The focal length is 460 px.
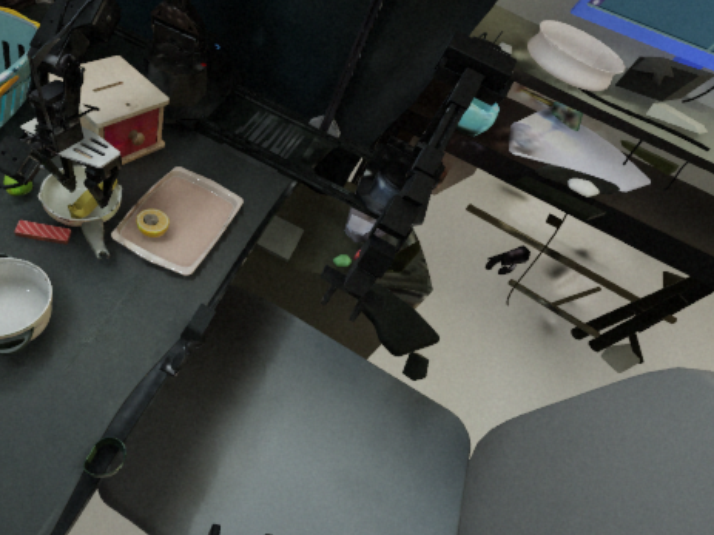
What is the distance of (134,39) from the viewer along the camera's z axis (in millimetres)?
991

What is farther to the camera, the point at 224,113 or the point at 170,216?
the point at 224,113

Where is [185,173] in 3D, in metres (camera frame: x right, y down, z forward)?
(-0.325, -0.176, 0.812)

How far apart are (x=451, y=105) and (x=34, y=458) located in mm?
687

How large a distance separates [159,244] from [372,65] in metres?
0.579

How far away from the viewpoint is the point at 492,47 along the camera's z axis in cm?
69.5

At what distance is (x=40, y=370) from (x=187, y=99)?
0.598 m

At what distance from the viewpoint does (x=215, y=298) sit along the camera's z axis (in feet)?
2.298

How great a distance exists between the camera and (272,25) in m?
0.964

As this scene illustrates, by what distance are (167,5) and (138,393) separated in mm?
671

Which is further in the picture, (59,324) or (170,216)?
(170,216)

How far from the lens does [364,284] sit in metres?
0.645

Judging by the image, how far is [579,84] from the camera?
1161mm

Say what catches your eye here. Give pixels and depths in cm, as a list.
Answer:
- white bowl (592, 56): 128.6 cm
- pink toy tray (181, 245): 72.7 cm

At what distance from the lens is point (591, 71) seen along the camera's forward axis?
1146 mm

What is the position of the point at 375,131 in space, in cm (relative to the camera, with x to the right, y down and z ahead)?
(2.8, -31.8, 109.4)

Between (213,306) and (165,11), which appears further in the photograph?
(165,11)

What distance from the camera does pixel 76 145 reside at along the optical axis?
58.5 centimetres
